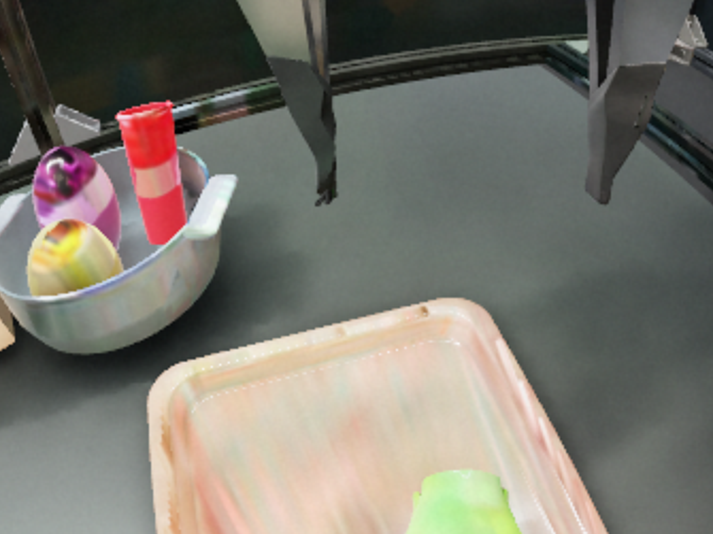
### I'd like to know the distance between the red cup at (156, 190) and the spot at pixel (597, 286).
Straight line: 8.8 in.

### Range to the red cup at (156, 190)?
It's 10.6 in away.

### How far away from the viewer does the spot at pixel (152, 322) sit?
Depth: 9.3 in.

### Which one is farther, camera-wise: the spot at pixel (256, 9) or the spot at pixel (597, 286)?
It's the spot at pixel (597, 286).

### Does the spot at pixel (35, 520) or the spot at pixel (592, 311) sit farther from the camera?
I think the spot at pixel (592, 311).

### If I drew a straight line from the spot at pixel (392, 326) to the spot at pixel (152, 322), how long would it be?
Around 4.1 in, point to point.

